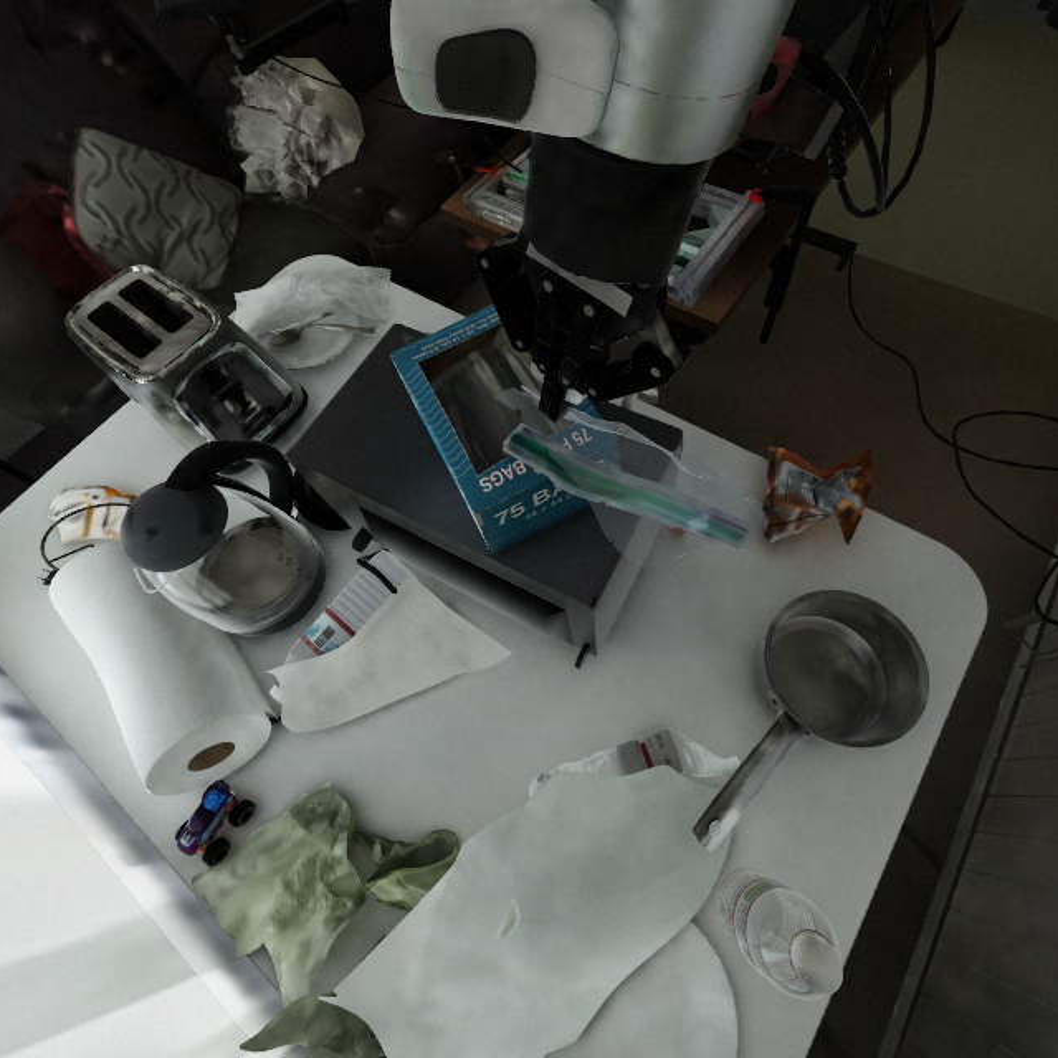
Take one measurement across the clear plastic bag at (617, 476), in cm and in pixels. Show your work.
True size ~ 16.7 cm
Edge pixels: (498, 393), (715, 545)
Size in the image = sqrt((715 - 498)**2 + (545 - 393)**2) = 265 px
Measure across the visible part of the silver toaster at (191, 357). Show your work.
True size ~ 15.7 cm
Edge pixels: (145, 408), (228, 317)
Size in the image = sqrt((228 - 145)**2 + (408 - 317)**2) = 123 px
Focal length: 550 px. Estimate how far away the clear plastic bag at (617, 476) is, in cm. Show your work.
Distance from the camera = focal length * true size / size in the image = 550 * 16.7 / 265 = 34.7 cm
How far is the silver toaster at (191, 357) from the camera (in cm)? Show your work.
Distance from the camera = focal length * true size / size in the image = 550 * 15.7 / 123 = 70.2 cm
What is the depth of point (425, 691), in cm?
64.3
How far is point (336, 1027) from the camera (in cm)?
45.3
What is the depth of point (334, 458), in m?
0.546
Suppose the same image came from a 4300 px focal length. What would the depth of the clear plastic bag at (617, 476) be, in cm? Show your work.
Distance from the camera = focal length * true size / size in the image = 4300 * 16.7 / 265 = 271.0 cm
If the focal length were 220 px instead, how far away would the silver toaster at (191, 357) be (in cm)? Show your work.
Distance from the camera = focal length * true size / size in the image = 220 * 15.7 / 123 = 28.1 cm
